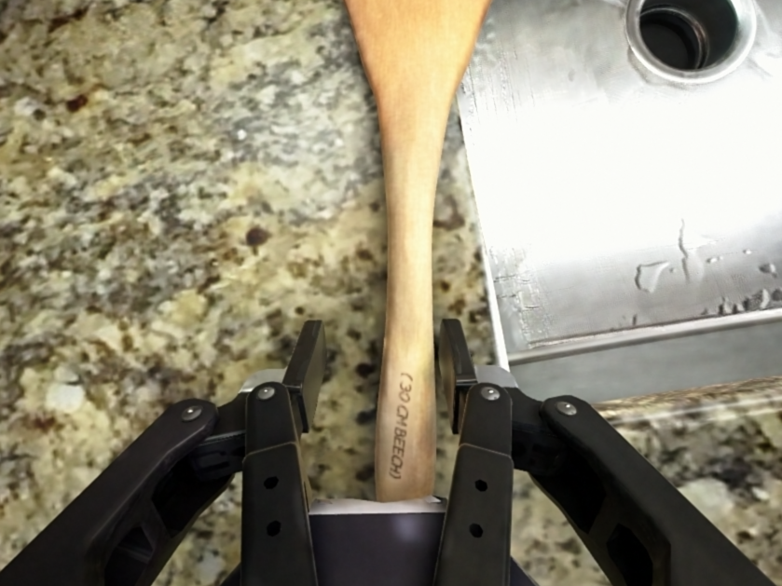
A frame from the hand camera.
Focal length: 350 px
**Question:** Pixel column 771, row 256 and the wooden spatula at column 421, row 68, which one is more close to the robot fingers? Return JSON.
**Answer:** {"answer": "wooden spatula"}

